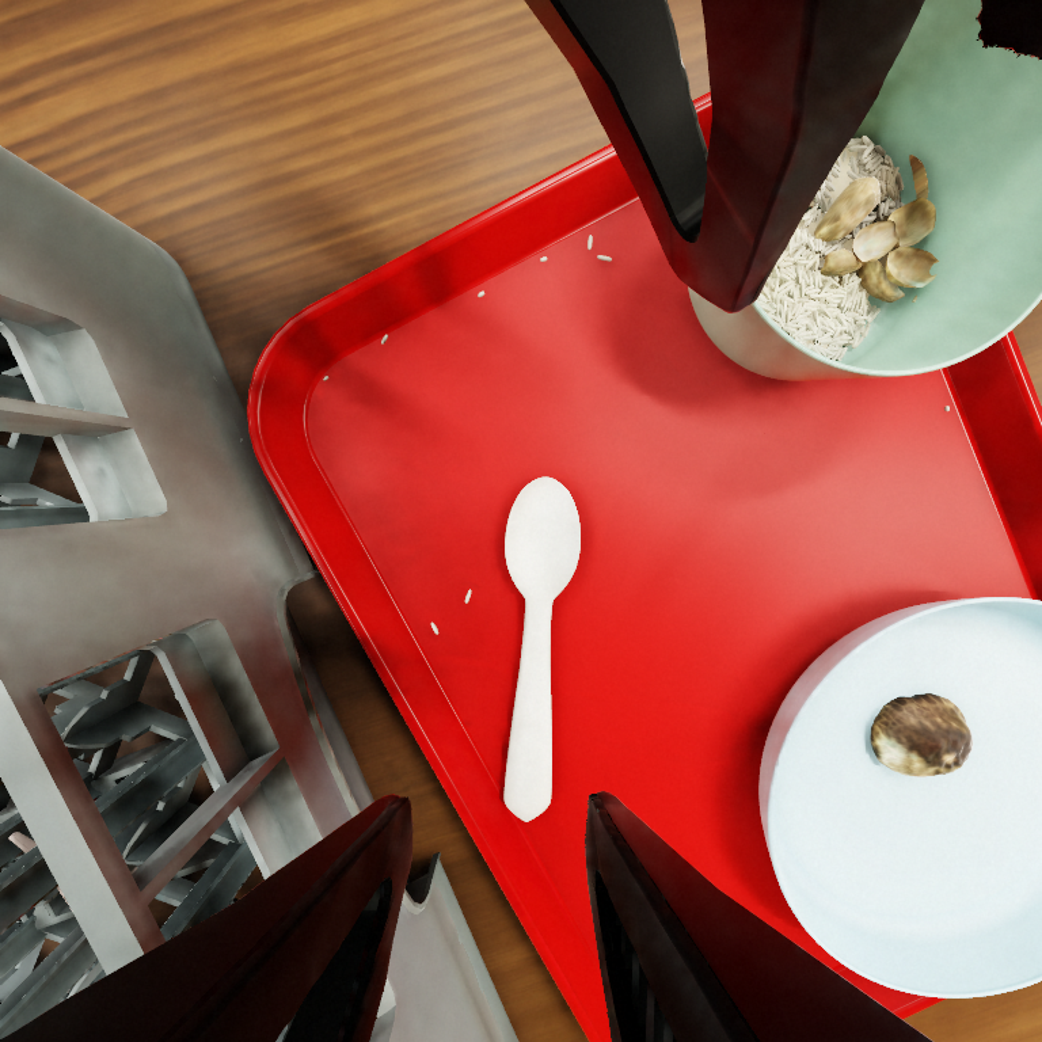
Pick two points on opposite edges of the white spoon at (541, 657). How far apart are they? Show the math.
Actual size ≈ 15.7 cm
Edge pixels: (541, 813), (543, 477)
Size in the image = √((543 - 541)² + (813 - 477)²) = 336 px
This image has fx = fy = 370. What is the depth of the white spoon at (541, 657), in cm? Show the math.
Distance from the camera = focal length · actual size / size in the image = 370 · 15.7 / 336 = 17.3 cm
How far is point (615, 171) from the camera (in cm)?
14.8
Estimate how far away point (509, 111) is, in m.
0.160
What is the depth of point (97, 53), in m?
0.155
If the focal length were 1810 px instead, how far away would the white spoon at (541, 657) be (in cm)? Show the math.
Distance from the camera = focal length · actual size / size in the image = 1810 · 15.7 / 336 = 84.6 cm
